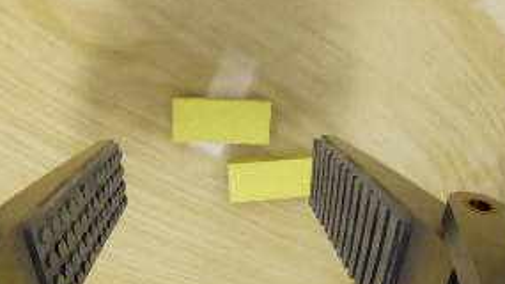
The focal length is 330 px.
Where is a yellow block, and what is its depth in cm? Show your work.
Pixel: (229, 123)
Edge pixels: (172, 120), (268, 120)
Span in pixels = 268 - 172 = 96 px
Physical span ~ 4.5 cm
Depth = focal length * physical span / span in pixels = 330 * 4.5 / 96 = 15.5 cm
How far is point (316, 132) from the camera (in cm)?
15.7
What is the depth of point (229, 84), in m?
0.151
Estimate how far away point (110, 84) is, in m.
0.151
